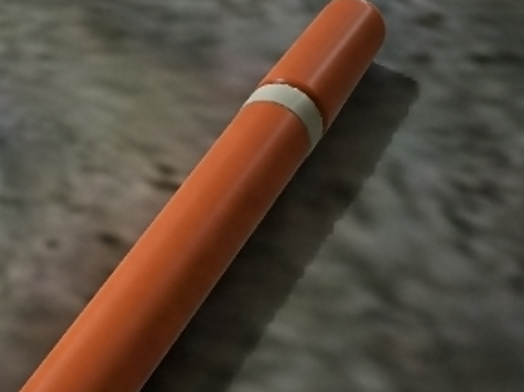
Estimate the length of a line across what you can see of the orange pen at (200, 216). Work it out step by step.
Physical size ≈ 1.5 cm
Edges: (174, 195), (241, 248)
Size in pixels = √((241 - 174)² + (248 - 195)²) = 85 px
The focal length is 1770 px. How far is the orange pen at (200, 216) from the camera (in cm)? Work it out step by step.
Distance = focal length · physical size / size in pixels = 1770 · 1.5 / 85 = 31.2 cm
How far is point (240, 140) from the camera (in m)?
0.323
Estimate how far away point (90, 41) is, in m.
0.381
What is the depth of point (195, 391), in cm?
29.3
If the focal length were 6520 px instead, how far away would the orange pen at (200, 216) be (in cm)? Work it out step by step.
Distance = focal length · physical size / size in pixels = 6520 · 1.5 / 85 = 115.1 cm
